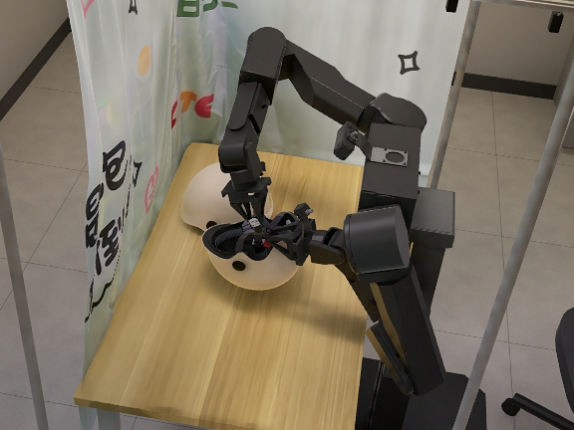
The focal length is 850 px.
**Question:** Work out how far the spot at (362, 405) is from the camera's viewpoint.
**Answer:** 247 cm.

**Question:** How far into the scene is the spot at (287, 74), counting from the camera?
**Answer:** 206 cm.

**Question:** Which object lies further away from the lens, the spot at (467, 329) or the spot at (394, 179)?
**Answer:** The spot at (467, 329).

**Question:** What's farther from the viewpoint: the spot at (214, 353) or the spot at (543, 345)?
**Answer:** The spot at (543, 345).

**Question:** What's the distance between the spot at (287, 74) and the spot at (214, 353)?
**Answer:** 70 cm.

